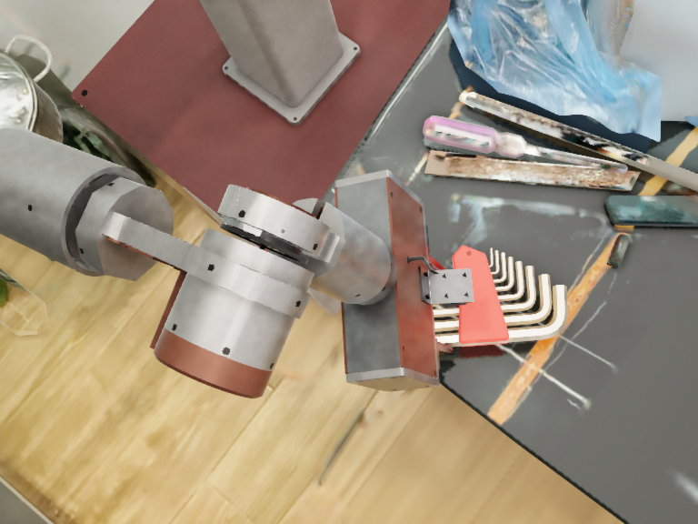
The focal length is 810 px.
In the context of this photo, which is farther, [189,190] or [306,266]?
[189,190]

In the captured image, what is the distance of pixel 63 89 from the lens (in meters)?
1.66

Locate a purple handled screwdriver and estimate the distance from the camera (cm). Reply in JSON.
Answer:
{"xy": [463, 133], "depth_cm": 78.8}

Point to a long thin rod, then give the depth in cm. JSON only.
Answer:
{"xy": [679, 178], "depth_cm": 75.3}

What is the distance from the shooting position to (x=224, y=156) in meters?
1.39

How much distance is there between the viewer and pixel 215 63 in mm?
1437

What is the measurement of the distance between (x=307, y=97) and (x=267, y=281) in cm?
100.1

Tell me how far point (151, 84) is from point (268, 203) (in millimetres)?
1097

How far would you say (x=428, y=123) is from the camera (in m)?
0.80

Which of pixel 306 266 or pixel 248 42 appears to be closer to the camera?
pixel 306 266

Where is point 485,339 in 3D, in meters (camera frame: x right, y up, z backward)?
(0.119, -0.068, -0.708)

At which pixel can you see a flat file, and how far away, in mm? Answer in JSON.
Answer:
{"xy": [456, 165], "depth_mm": 803}

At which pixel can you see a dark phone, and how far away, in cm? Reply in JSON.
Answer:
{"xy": [670, 211], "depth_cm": 75.9}

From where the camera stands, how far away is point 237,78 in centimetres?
141.0

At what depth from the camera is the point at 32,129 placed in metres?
1.32

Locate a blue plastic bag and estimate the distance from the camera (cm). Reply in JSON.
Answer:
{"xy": [557, 52], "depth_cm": 74.1}

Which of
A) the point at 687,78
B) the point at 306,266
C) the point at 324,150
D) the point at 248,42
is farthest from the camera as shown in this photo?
the point at 324,150

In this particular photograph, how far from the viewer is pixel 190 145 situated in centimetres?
140.4

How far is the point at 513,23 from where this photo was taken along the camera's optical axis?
30.16 inches

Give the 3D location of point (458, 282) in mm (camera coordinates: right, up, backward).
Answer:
(86, -16, -638)

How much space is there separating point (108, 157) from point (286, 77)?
1.457 feet

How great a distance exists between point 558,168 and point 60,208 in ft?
1.59
